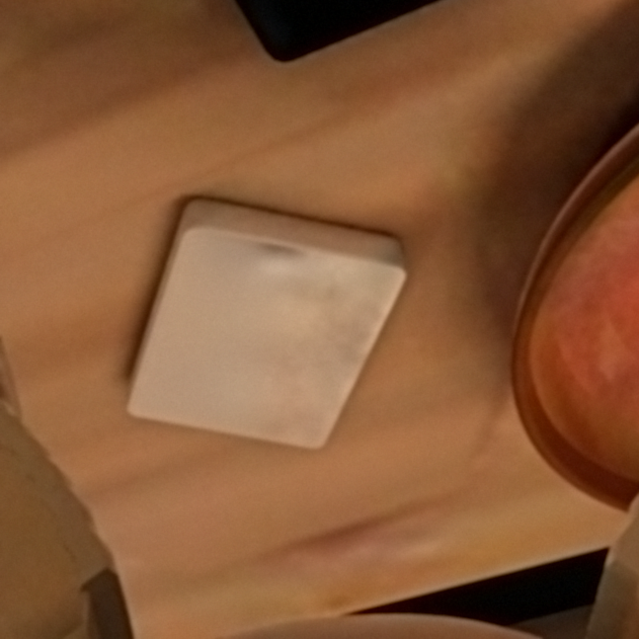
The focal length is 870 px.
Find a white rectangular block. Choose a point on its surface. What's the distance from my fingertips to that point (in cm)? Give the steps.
Where the fingertips would meet: at (373, 298), depth ≈ 18.4 cm
White rectangular block: at (275, 320), depth ≈ 29.3 cm
Forward = object depth - fingertip depth = 29.3 - 18.4 = 10.9 cm
Right of the fingertips ≈ -3.4 cm
Down from the fingertips ≈ 1.2 cm
Total distance = sqrt(forward^2 + right^2 + down^2) = sqrt(10.9^2 + (-3.4)^2 + 1.2^2) = 11.5 cm
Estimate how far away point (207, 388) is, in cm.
31.2
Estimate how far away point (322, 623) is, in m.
0.087
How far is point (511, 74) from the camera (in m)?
0.260
